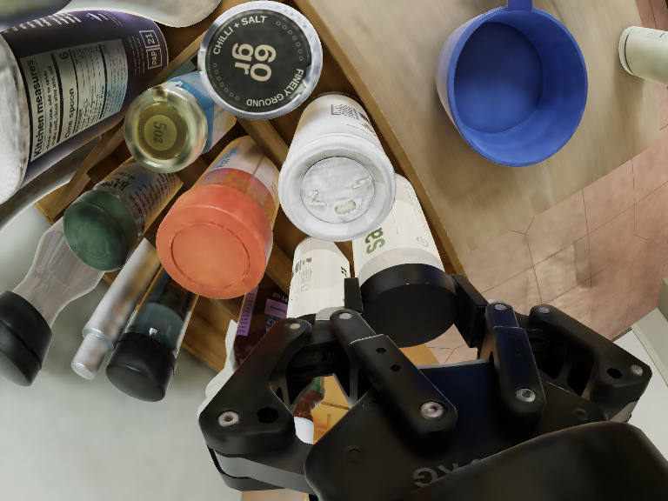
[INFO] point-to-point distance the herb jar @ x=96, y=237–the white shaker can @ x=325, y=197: 13 cm
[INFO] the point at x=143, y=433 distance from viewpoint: 22 cm
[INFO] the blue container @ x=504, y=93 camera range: 21 cm
